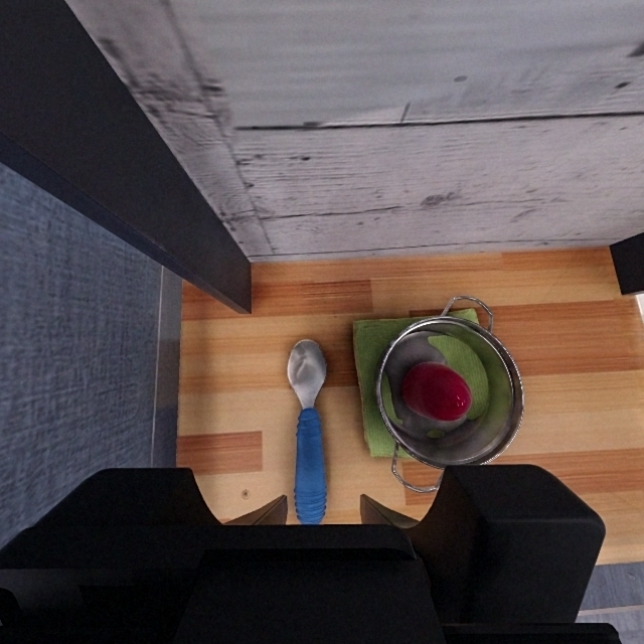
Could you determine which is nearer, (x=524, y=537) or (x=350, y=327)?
(x=524, y=537)

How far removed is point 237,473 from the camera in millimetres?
178

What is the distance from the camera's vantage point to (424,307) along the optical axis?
0.655 ft

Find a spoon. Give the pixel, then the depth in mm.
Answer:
(309, 356), 188 mm

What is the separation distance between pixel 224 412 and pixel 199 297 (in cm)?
9.9

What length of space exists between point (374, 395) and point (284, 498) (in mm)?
91

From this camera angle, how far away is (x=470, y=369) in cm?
18.1

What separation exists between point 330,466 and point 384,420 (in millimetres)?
68

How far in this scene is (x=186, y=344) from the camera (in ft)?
0.631

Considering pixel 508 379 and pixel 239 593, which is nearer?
pixel 239 593

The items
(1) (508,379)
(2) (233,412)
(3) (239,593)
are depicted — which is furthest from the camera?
(2) (233,412)

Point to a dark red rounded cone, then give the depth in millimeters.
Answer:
(441,385), 146 millimeters

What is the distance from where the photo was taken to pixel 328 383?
189mm

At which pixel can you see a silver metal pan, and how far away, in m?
(482,431), 0.166 m

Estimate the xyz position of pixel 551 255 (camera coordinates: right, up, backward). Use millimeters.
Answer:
(209, 61, -209)

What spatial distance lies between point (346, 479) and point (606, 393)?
22.6cm

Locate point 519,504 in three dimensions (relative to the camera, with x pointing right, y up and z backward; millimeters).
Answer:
(32, -30, -37)

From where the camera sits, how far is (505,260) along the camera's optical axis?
0.207 metres

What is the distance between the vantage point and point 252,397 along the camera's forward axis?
187 mm

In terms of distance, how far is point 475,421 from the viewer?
0.176 meters
